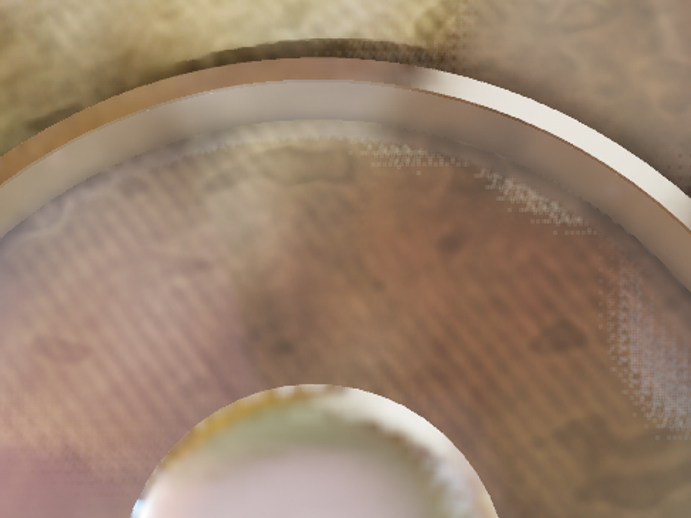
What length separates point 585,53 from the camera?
21.0cm

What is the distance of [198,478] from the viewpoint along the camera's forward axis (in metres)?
0.12

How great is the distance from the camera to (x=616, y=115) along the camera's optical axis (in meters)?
0.21

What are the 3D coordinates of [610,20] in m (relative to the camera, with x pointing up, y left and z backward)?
(0.046, -0.052, -0.212)

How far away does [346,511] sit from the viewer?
12.2 cm

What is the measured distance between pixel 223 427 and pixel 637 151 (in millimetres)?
112

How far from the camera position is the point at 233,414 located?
0.13 m

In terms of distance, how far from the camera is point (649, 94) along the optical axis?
0.21 meters

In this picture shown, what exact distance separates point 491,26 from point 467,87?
0.077 ft

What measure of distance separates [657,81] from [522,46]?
2.7 cm

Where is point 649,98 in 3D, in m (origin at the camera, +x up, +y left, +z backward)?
(0.031, -0.058, -0.208)

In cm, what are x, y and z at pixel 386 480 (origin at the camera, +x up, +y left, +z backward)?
(-2.6, -0.5, -12.4)

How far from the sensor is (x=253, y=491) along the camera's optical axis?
12.3cm

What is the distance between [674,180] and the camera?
0.20m

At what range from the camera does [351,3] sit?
21.3 centimetres
